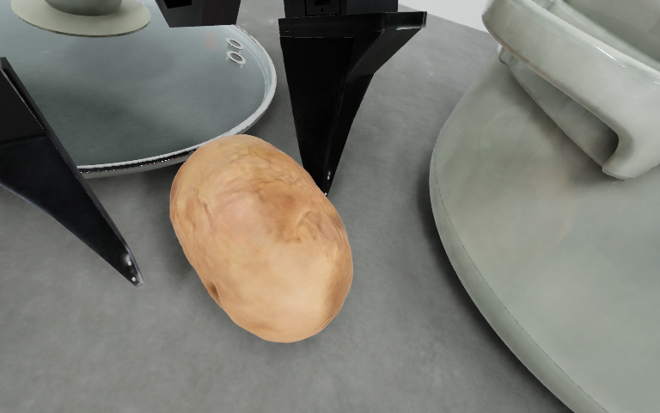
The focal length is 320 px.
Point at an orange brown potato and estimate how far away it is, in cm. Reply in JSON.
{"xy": [261, 261], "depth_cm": 9.6}
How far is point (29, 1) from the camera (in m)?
0.185
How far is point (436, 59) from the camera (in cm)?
38.2
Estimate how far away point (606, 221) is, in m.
0.093
